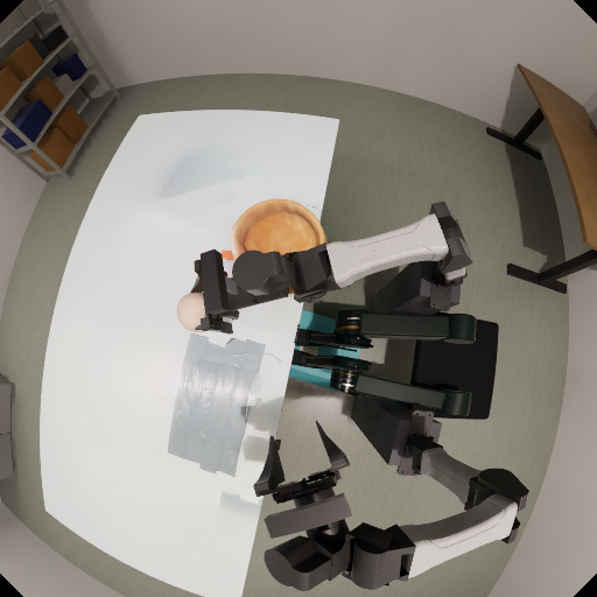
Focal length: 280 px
**Question:** In the actual world, the point at <483, 246> is how far from the point at <292, 376>? Roughly is fine.
**Answer:** about 5 feet

**Question:** Depth difference? the point at <483, 246> vs. the point at <378, 266>. Roughly is fine.
**Answer:** about 4 feet

**Question:** What distance is the point at <404, 181> from the camera at? Roughly is fine.
**Answer:** about 5 feet

**Question:** What's the distance to the point at <503, 266> from the camera position? Roughly is fine.
**Answer:** about 5 feet

